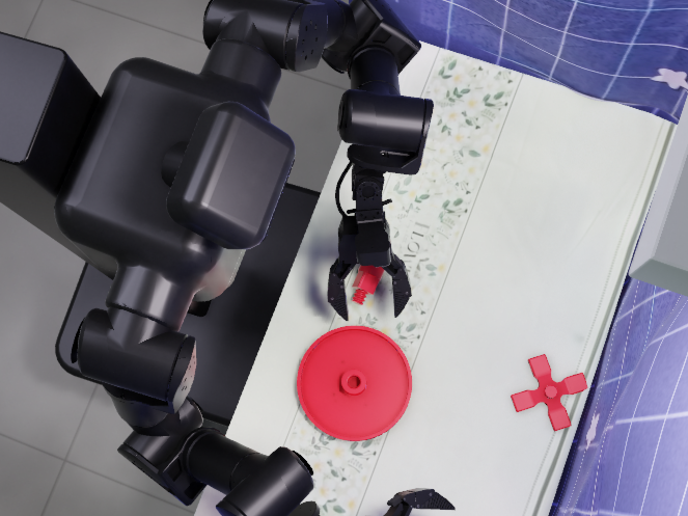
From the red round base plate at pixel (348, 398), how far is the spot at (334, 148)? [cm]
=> Estimated: 105 cm.
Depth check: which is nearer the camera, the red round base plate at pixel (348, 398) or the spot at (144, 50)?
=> The red round base plate at pixel (348, 398) is nearer.
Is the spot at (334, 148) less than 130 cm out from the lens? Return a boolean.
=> False
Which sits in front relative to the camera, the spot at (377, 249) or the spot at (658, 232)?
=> The spot at (658, 232) is closer to the camera.
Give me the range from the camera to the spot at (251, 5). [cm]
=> Around 116 cm.
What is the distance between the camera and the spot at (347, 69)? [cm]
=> 146 cm.
